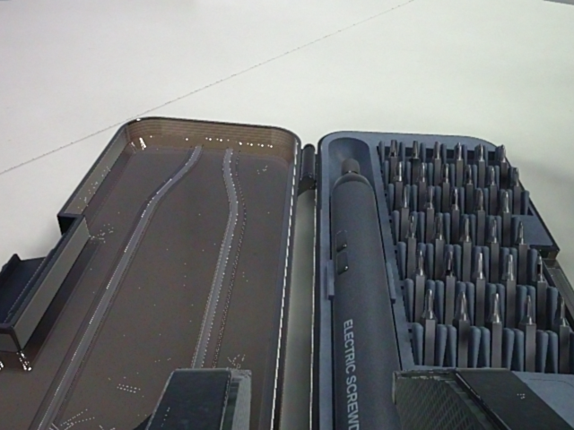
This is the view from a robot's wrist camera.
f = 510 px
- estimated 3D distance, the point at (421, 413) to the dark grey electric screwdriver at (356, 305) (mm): 62
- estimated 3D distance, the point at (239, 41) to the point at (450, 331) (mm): 314
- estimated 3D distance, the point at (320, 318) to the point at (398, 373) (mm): 52
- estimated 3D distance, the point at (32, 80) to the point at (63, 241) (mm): 204
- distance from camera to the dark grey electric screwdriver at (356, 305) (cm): 13.6
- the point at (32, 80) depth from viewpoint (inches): 12.6
